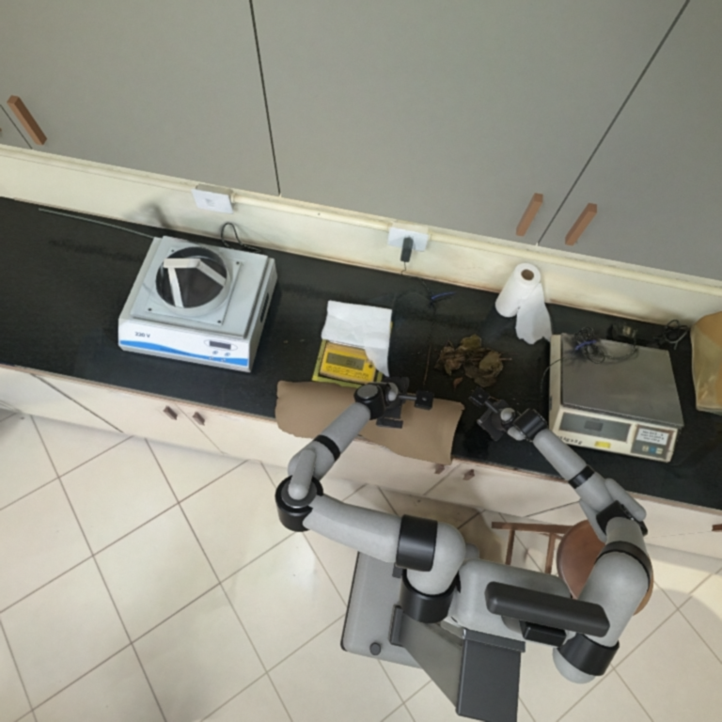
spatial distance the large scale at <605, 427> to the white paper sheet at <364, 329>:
0.8 metres
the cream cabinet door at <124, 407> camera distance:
1.8 metres
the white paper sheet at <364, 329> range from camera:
1.5 metres
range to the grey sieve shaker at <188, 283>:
1.5 metres
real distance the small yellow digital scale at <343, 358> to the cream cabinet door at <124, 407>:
0.9 metres
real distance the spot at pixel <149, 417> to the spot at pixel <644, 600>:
1.8 metres
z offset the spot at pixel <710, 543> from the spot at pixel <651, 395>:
0.5 metres
